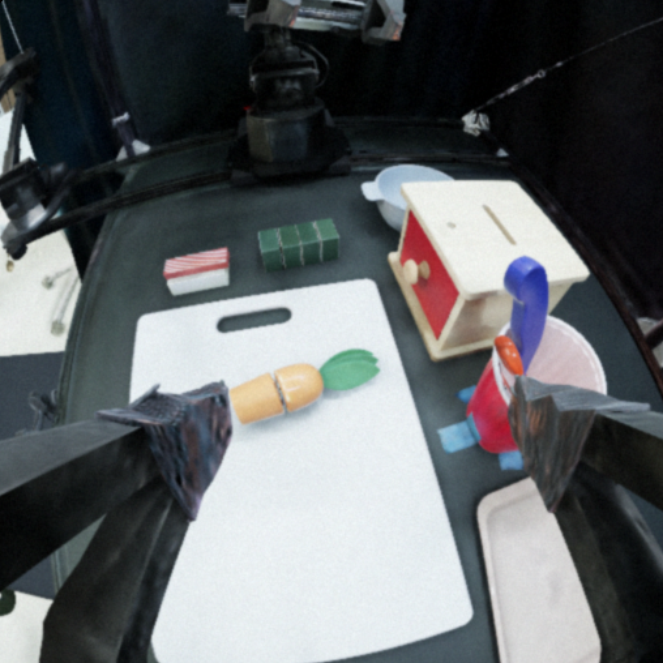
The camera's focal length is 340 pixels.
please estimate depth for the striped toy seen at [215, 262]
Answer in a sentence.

The z-distance from the camera to the striped toy seen at [215, 262] is 362 mm.

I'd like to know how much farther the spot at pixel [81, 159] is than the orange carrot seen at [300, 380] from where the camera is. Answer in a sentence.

Relative to the orange carrot seen at [300, 380], the spot at pixel [81, 159] is further back by 309 mm.

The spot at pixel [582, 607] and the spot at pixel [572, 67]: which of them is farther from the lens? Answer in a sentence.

Of the spot at pixel [582, 607] and the spot at pixel [572, 67], the one sitting further away is the spot at pixel [572, 67].

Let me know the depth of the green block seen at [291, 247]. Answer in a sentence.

The range from the camera to the green block seen at [291, 247] is 371 mm.

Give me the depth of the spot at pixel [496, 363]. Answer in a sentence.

The range from the camera to the spot at pixel [496, 363] is 206 mm.

